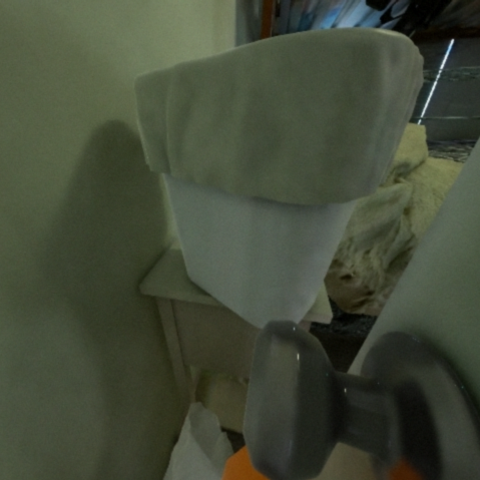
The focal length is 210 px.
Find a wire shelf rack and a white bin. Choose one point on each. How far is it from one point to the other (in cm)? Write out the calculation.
Wire shelf rack: at (426, 76), depth ≈ 106.0 cm
White bin: at (275, 161), depth ≈ 14.6 cm
Offset across the image ≈ 124.6 cm
Depth offset = 106.0 - 14.6 = 91.4 cm
Total distance = √(offset across the image² + depth offset²) = √(124.6² + 91.4²) = 154.5 cm
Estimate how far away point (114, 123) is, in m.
0.272
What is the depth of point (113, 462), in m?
0.343
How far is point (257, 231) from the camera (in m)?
0.197
